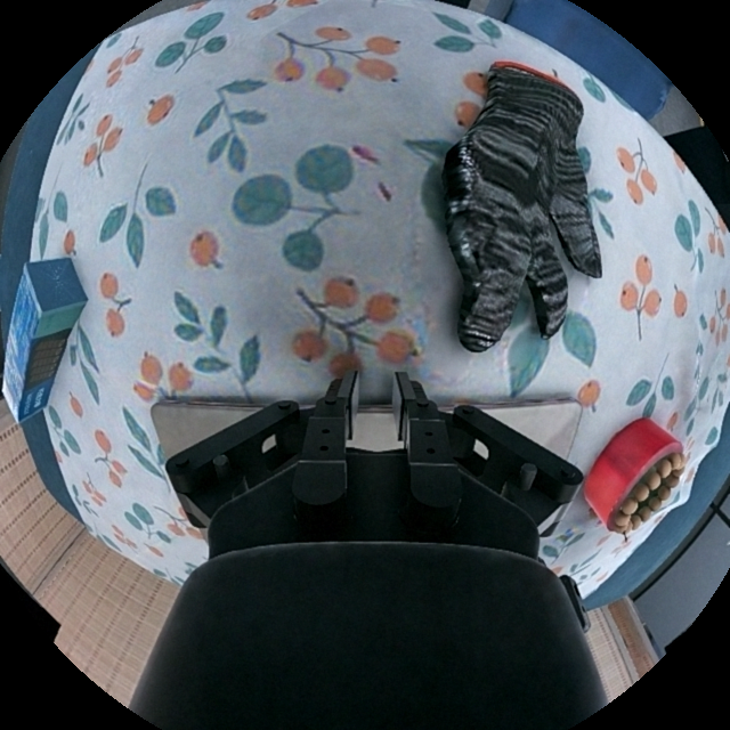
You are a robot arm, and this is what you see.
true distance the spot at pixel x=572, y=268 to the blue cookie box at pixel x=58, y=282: 36.2 centimetres.
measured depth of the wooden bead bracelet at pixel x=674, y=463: 12.4 centimetres.
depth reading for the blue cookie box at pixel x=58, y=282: 12.3 centimetres.
